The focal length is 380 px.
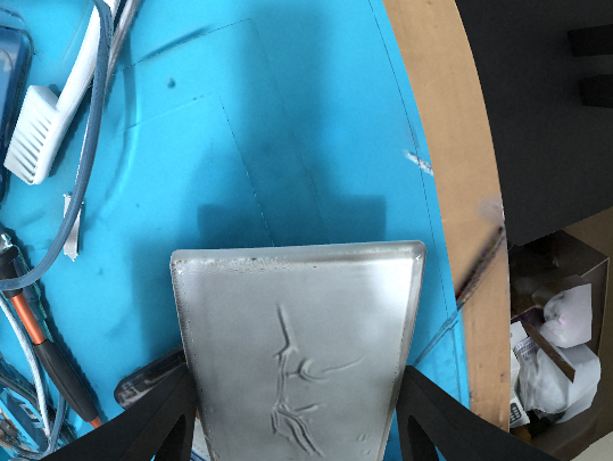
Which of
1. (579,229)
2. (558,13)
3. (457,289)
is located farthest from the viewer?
(579,229)

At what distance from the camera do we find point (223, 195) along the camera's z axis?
0.123 m

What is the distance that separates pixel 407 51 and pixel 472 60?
0.024 m

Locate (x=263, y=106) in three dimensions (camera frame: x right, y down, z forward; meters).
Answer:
(-0.014, -0.039, 0.115)

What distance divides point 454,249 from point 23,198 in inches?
6.59

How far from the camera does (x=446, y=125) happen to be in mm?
120

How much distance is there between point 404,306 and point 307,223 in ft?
0.160

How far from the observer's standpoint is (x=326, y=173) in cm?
12.2

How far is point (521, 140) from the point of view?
22.92 inches

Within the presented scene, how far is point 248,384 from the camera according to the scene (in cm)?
9.7

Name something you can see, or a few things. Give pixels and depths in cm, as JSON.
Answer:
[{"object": "silver phone battery", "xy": [344, 345], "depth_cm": 9.4}]

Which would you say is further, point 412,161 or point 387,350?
point 412,161

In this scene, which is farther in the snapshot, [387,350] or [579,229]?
[579,229]

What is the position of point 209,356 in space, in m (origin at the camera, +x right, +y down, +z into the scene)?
(-0.025, 0.033, 0.094)

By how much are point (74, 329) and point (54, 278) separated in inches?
0.96

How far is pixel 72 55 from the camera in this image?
0.340 ft

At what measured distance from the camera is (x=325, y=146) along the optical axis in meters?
0.119

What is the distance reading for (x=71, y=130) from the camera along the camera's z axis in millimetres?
113
